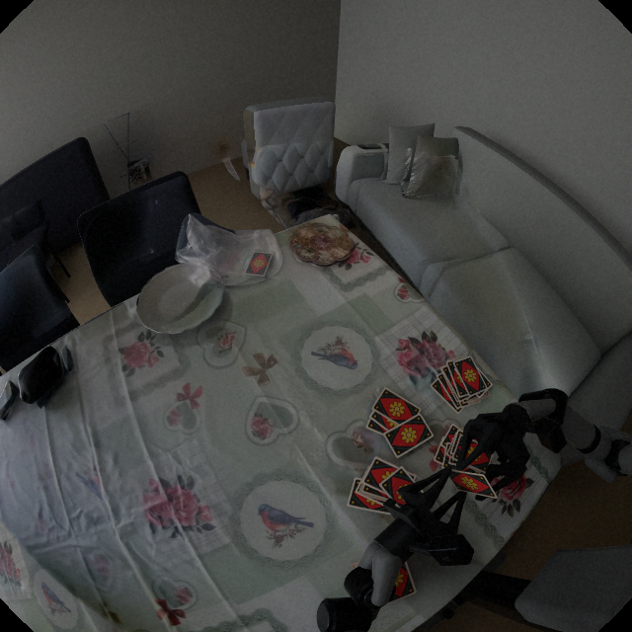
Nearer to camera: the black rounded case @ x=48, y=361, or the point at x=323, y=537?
Closer: the point at x=323, y=537
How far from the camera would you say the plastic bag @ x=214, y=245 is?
About 68.2 cm.
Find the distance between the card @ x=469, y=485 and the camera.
The depth is 32.6 cm.
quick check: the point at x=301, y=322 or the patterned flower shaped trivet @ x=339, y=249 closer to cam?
That's the point at x=301, y=322.
